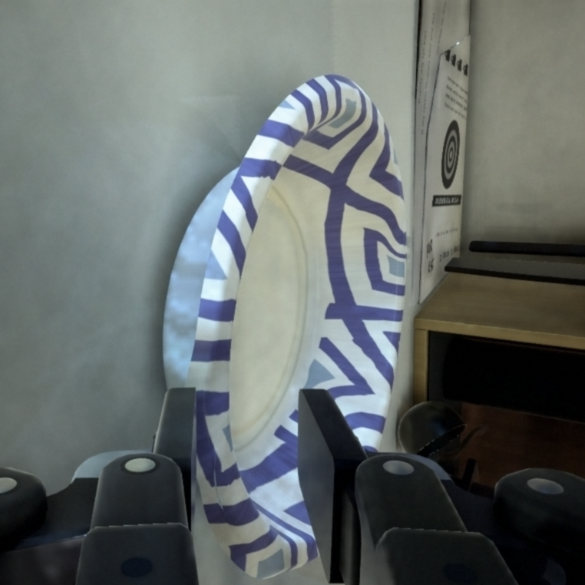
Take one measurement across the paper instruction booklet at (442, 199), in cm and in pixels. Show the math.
True size ≈ 15.5 cm
Opposite edges: (438, 282), (450, 48)
Size in the image = sqrt((450 - 438)^2 + (282 - 48)^2) = 234 px
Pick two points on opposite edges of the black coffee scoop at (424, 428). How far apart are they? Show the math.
True size ≈ 3.9 cm
Opposite edges: (400, 445), (453, 409)
Size in the image = sqrt((453 - 400)^2 + (445 - 409)^2) = 64 px
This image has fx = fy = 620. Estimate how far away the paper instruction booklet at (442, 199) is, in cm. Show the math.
Depth = focal length * true size / size in the image = 620 * 15.5 / 234 = 41.1 cm
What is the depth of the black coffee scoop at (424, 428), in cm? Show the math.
Depth = focal length * true size / size in the image = 620 * 3.9 / 64 = 37.8 cm
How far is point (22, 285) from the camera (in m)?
0.14
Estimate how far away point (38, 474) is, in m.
0.14
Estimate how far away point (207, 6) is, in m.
0.18
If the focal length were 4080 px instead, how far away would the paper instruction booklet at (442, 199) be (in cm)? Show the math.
Depth = focal length * true size / size in the image = 4080 * 15.5 / 234 = 270.3 cm
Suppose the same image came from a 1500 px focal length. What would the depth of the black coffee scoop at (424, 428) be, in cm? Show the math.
Depth = focal length * true size / size in the image = 1500 * 3.9 / 64 = 91.4 cm
